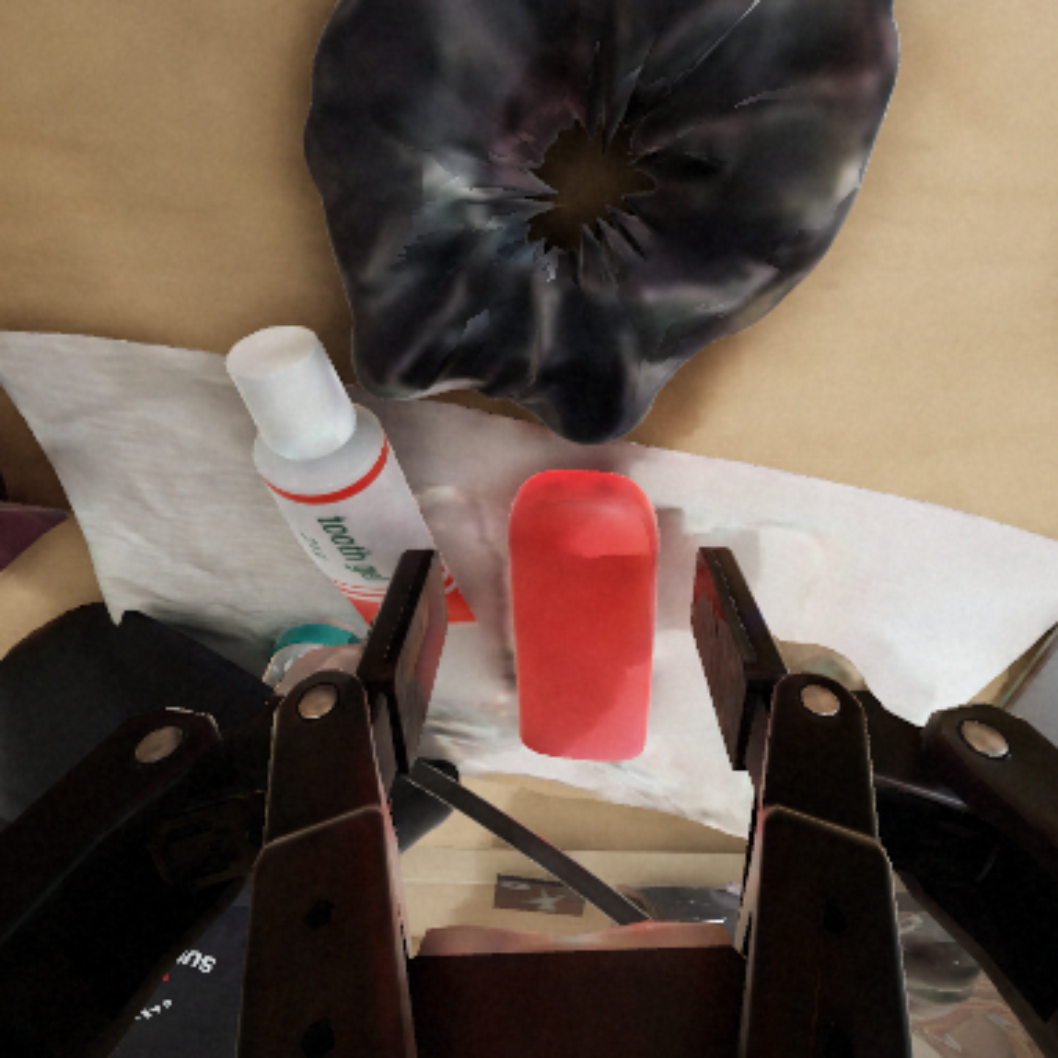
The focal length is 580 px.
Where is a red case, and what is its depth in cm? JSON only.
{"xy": [567, 592], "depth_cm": 14.0}
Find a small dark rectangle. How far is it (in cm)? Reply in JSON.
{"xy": [509, 893], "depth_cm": 28.8}
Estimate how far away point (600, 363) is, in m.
0.104
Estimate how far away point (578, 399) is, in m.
0.107
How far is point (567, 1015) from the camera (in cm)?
5.0
